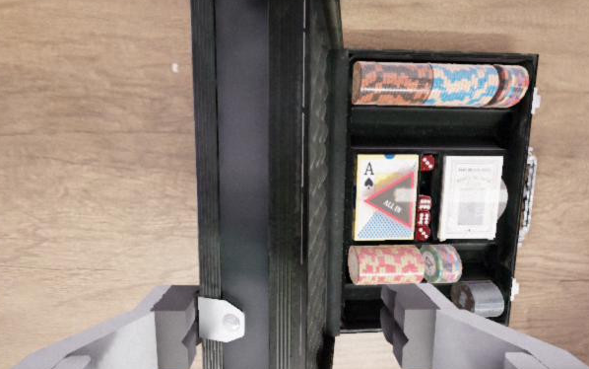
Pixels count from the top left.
What's the range from the camera to the surface at (571, 225)? Measure in cm. No need to be exact. Leave out the unit.

35

Say the depth of the white card pack seen at (449, 177). Measure in cm. No need to be exact. Leave out the unit.

29

farther from camera: the surface at (356, 133) than the surface at (234, 135)? (Y/N)

Y

am i right that the surface at (369, 236) is further from camera than the surface at (220, 158)
(Y/N)

Y

